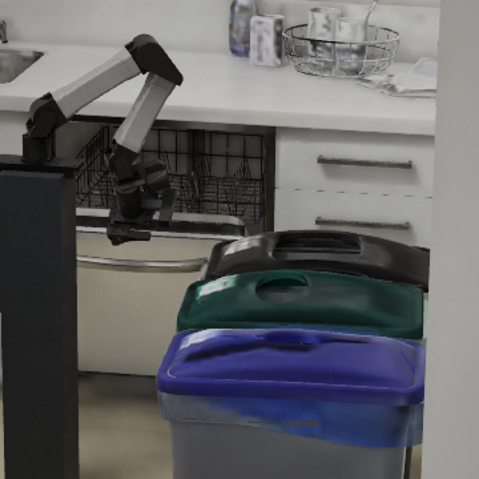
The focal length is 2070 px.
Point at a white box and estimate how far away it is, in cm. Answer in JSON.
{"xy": [261, 24], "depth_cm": 561.0}
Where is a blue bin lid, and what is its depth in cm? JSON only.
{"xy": [317, 378], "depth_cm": 407.0}
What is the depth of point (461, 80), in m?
3.78
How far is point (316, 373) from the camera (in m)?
4.08
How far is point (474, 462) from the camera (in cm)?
400.2
